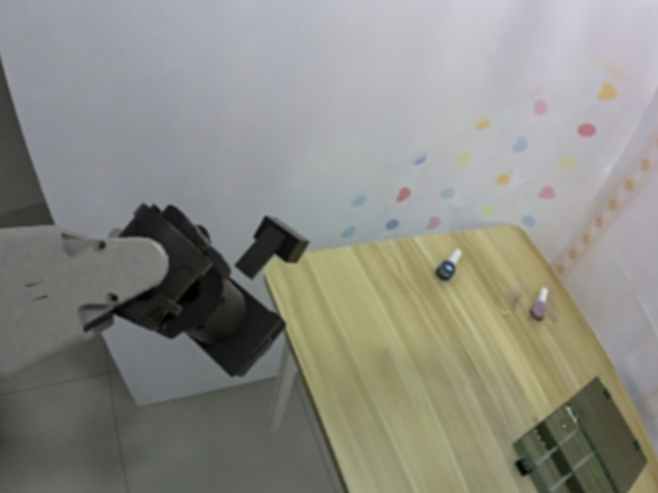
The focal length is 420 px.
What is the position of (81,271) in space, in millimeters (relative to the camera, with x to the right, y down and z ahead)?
(-133, 10, 201)

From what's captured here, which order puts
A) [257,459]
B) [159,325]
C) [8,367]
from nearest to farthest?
1. [8,367]
2. [159,325]
3. [257,459]

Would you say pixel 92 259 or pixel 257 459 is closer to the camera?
pixel 92 259

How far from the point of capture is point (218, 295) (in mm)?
299

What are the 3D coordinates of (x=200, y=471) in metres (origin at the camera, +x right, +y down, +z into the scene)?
(-0.365, 0.657, 1.077)

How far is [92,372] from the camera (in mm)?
1211

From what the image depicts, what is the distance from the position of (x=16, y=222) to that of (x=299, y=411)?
5.070 ft

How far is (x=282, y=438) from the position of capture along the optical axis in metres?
1.204

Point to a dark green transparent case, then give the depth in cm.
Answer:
(581, 479), 53.0 cm

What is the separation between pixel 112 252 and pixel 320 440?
3.885ft

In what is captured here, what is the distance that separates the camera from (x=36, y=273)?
0.633ft

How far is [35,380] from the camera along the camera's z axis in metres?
1.136

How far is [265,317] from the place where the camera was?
1.170ft

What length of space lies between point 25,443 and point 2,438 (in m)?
0.096

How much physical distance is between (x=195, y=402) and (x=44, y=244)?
117.3 cm

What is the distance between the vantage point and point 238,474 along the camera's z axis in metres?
1.096

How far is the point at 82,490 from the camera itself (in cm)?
94.1
